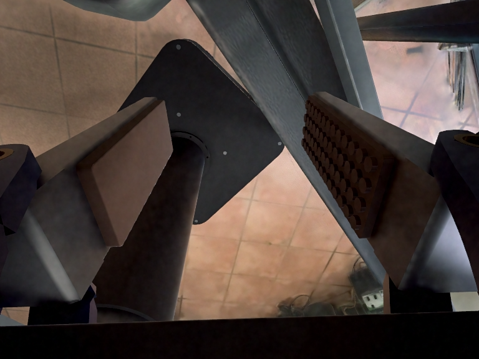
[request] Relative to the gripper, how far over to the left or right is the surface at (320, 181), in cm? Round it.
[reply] right 8
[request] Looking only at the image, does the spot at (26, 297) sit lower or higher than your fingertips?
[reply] lower
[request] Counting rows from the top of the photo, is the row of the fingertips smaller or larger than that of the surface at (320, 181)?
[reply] smaller
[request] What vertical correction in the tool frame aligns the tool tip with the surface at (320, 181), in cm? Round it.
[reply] down 9
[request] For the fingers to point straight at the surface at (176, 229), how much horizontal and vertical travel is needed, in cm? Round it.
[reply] left 11 / down 29
